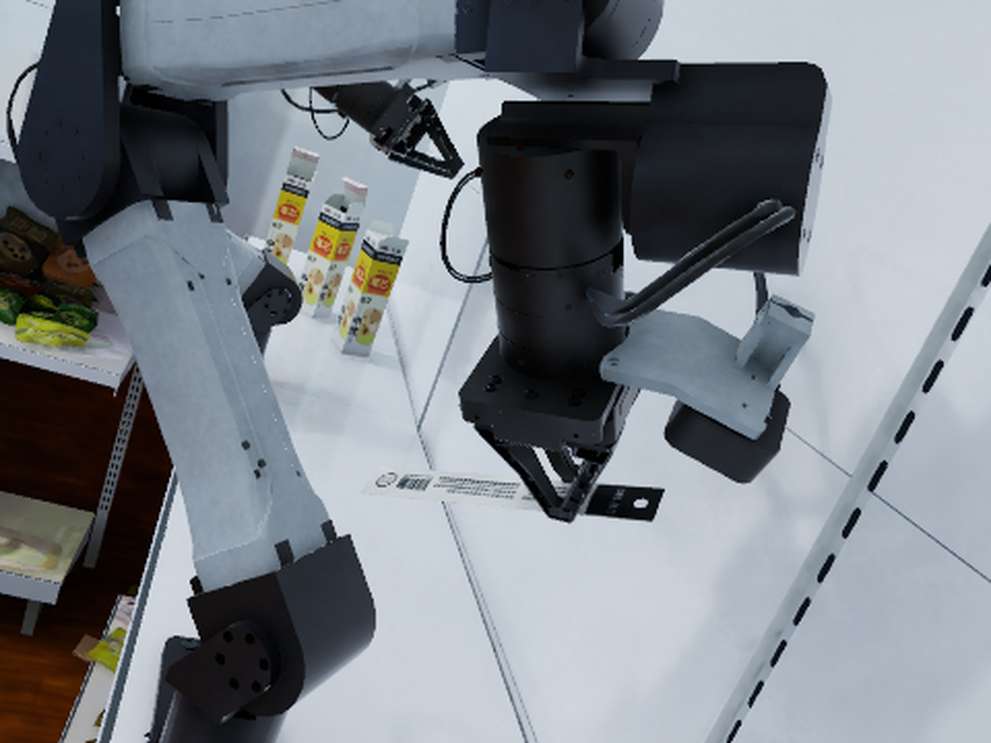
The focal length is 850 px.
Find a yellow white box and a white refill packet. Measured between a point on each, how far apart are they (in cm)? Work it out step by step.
Yellow white box: pixel (331, 230), depth ≈ 132.0 cm
White refill packet: pixel (510, 496), depth ≈ 46.9 cm
Difference across the image ≈ 33.3 cm
Depth difference = 132.0 - 46.9 = 85.1 cm
Straight-line distance = sqrt(difference across the image^2 + depth difference^2) = sqrt(33.3^2 + 85.1^2) = 91.4 cm
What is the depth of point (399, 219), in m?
2.282
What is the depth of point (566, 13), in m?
0.301
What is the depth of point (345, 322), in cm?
126.1
